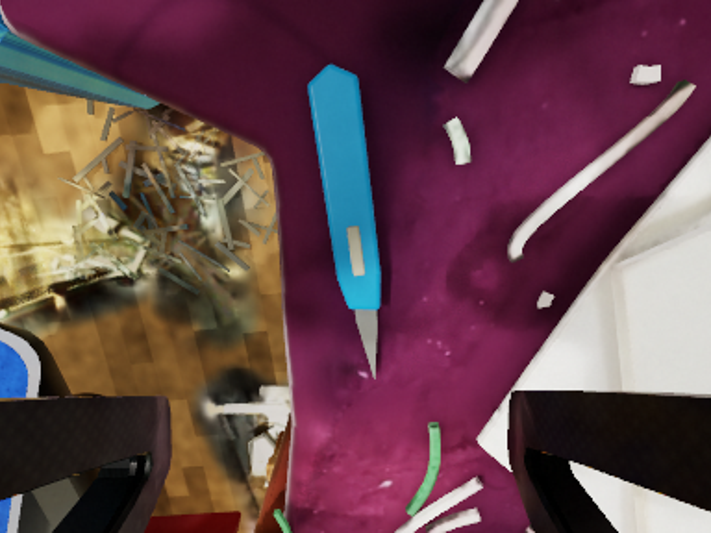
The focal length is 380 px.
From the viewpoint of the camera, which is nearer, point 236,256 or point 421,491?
point 421,491

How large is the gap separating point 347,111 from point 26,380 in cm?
29.3

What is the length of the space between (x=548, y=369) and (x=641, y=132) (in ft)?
0.433

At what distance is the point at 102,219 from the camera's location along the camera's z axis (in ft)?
2.271

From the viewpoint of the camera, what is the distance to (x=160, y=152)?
65.6 cm

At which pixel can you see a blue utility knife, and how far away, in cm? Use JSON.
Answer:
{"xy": [350, 215], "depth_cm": 20.3}

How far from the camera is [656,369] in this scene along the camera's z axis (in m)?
0.173

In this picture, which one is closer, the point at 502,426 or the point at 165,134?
the point at 502,426

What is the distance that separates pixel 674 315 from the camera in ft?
0.556

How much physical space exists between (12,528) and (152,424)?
0.401 meters

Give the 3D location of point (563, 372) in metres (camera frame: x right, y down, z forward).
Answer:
(0.108, 0.055, 0.197)

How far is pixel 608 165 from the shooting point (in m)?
0.201

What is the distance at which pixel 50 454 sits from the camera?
0.131 ft

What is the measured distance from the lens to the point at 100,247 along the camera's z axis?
0.700 m

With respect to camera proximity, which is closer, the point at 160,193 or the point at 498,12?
the point at 498,12

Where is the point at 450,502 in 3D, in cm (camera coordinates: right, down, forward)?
(6.4, 15.9, 25.6)

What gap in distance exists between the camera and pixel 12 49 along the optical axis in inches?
8.50

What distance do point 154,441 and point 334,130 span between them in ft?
0.544
